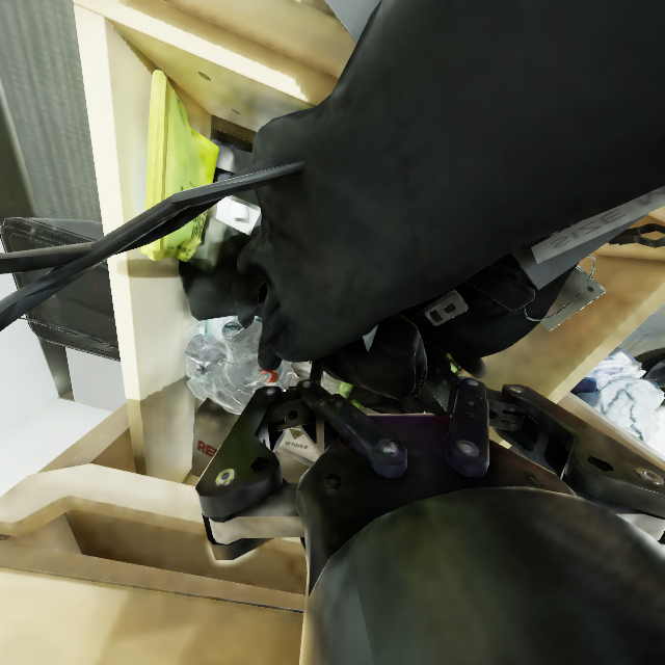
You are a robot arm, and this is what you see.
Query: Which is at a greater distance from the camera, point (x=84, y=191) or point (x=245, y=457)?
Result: point (x=84, y=191)
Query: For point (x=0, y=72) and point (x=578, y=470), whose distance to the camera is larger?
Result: point (x=0, y=72)
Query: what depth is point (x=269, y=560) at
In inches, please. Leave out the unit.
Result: 6.9
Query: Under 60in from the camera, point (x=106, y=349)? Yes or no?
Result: yes
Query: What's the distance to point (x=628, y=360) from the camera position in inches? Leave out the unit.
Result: 29.7
